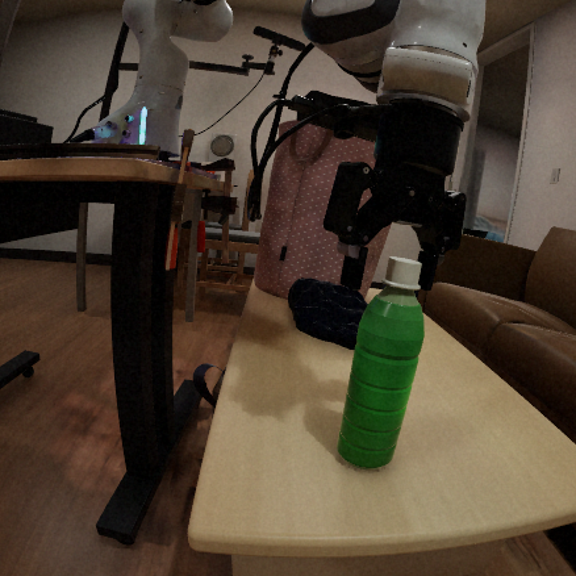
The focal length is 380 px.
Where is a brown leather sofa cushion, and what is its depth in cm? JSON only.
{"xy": [529, 353], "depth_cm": 101.5}
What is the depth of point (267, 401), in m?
0.48
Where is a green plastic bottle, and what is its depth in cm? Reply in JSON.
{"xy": [385, 343], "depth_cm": 33.0}
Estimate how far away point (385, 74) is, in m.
0.23
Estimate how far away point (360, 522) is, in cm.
30.1
